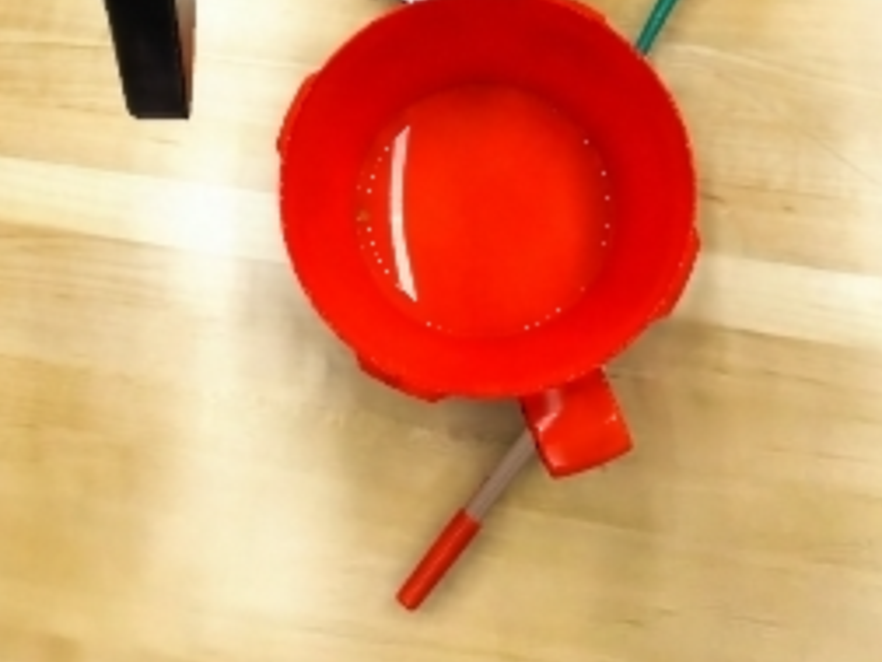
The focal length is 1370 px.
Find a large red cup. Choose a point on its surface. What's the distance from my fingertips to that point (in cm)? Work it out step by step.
Where the fingertips would meet: at (537, 102), depth ≈ 17.0 cm
Large red cup: at (509, 141), depth ≈ 52.6 cm
Forward = object depth - fingertip depth = 52.6 - 17.0 = 35.6 cm
Right of the fingertips ≈ 6.4 cm
Down from the fingertips ≈ -0.2 cm
Straight-line distance = √(forward² + right² + down²) = √(35.6² + 6.4² + (-0.2)²) = 36.2 cm
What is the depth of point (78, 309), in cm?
55.2
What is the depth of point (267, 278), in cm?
54.1
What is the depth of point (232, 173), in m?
0.548
